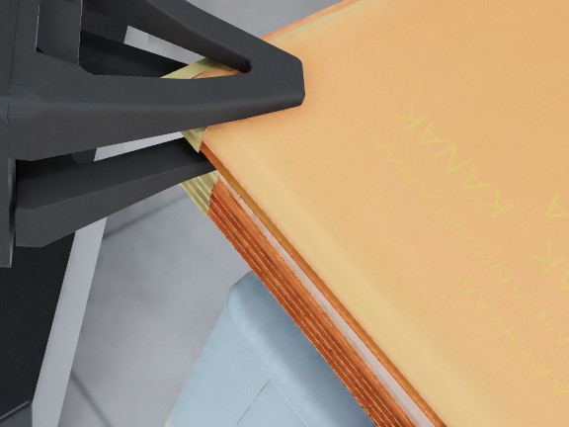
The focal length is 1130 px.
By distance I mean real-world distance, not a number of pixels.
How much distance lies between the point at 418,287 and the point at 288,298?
0.17 metres

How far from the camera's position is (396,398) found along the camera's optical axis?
39.0cm

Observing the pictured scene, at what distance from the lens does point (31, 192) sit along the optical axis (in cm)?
28.7

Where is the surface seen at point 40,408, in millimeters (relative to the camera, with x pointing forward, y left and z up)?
(712, 154, -124)

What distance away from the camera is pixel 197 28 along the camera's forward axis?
295mm

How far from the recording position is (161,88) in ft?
0.91

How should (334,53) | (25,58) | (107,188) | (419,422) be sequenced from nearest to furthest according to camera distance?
(25,58)
(107,188)
(334,53)
(419,422)

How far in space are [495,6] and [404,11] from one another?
1.12 inches

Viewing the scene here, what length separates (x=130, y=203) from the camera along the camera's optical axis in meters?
0.30

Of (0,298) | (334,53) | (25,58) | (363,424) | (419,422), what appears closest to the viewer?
(25,58)

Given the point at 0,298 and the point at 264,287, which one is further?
the point at 0,298

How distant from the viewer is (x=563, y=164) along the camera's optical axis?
30.2 cm

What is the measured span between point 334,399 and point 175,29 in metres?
0.20

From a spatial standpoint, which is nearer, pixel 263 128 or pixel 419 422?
pixel 263 128

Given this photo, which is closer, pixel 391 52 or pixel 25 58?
pixel 25 58

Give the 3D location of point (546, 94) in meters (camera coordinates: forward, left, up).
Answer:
(0.316, -0.073, 0.033)

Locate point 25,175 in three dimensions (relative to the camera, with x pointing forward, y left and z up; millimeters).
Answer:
(289, 67, 10)

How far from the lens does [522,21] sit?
0.33 metres

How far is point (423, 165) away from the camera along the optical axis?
29.3cm

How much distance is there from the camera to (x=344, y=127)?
0.972ft

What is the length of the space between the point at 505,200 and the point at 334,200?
4.5cm

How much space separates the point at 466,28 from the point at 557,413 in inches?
4.72

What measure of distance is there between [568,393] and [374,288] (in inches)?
1.99
